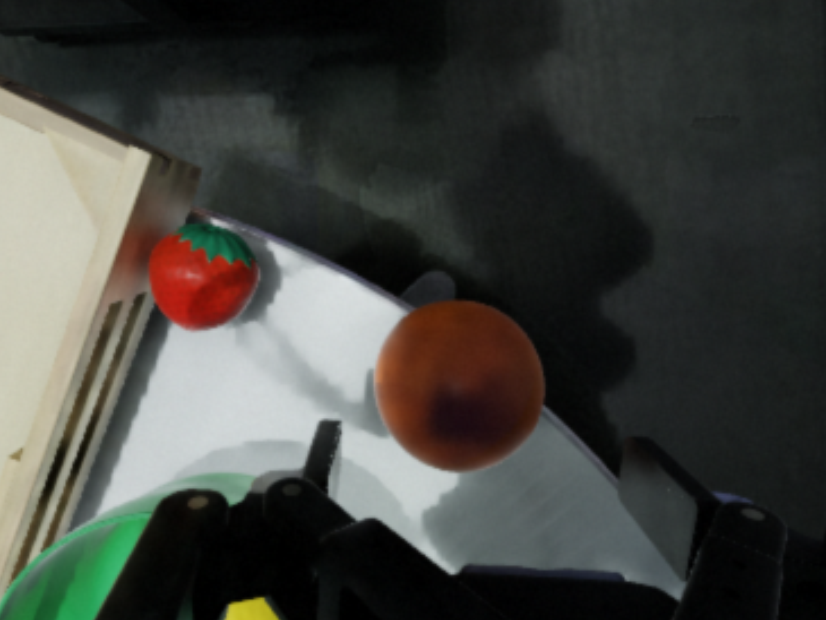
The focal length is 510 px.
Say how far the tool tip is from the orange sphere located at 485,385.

It measures 0.8 inches.

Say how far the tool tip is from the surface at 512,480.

It measures 4.4 inches.

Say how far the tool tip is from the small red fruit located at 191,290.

It measures 4.9 inches.

